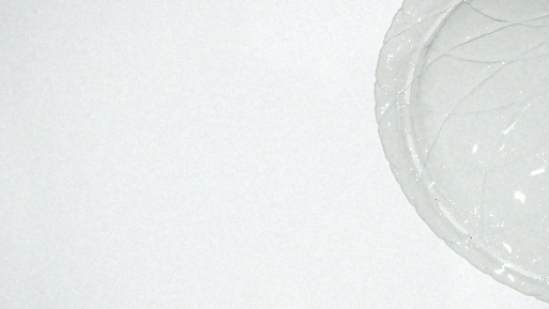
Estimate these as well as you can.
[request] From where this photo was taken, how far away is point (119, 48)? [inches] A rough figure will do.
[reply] Around 11 inches
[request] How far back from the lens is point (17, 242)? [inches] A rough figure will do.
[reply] Around 10 inches
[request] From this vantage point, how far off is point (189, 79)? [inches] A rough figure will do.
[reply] Around 11 inches
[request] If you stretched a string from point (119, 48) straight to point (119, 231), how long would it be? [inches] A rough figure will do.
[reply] Around 2 inches
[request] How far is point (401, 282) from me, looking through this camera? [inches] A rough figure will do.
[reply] Around 10 inches
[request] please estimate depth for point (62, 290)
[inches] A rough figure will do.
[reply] Around 10 inches
